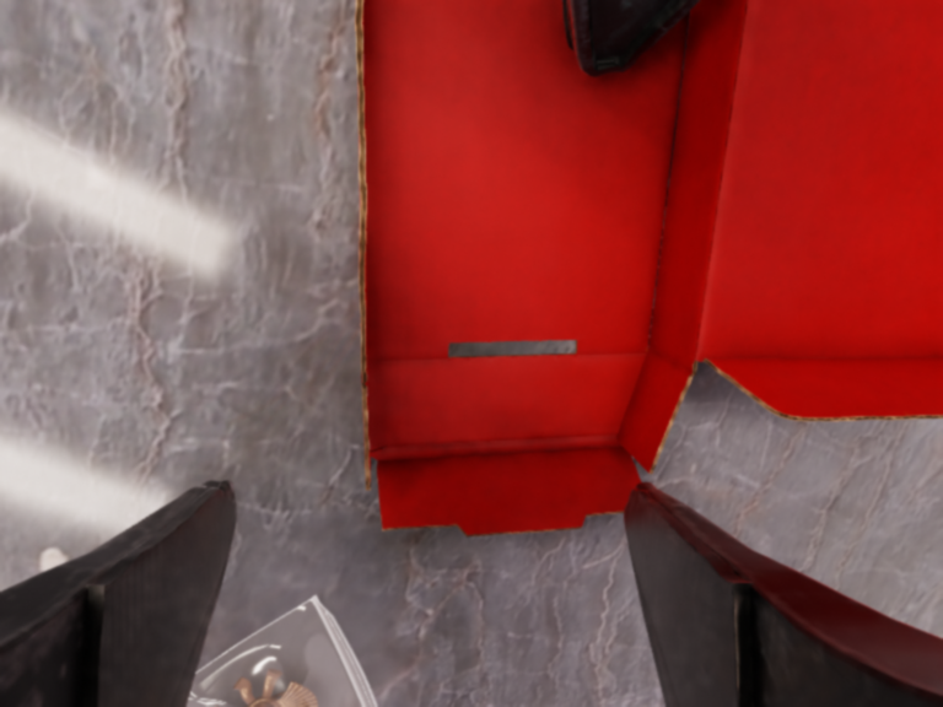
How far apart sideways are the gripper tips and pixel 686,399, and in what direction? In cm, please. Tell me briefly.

About 7.0 cm right.

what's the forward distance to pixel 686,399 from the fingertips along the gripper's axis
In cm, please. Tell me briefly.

Approx. 4.7 cm.

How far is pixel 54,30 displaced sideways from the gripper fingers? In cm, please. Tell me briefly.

About 7.7 cm left.

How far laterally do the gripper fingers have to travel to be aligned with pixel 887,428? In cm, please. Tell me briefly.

Roughly 13.9 cm right.

